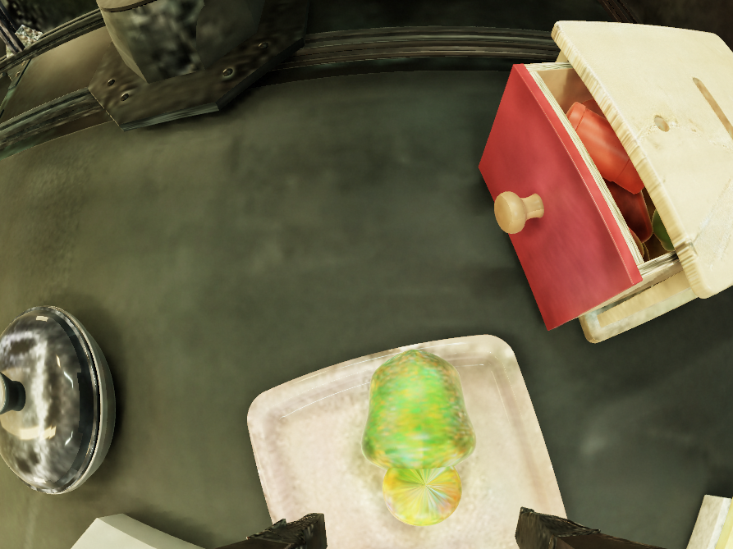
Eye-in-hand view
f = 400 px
Measured at the fingertips, my distance to the wooden box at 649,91 is 20.1 centimeters.
The side offset from the fingertips to the point at 355,347 works out to 3.5 centimeters to the left.
The TCP must translate sideways to align with the lidded pan at 31,441, by 21.8 centimeters to the left.
Per the wrist feed, pointing the jaws at the point at 355,347 needs a move up.
Ignoring sideways offset, the lidded pan at 31,441 is ahead of the fingertips along the approach axis by 3.0 centimeters.
Measured along the approach axis, the fingertips are short of the point at 355,347 by 11.5 centimeters.
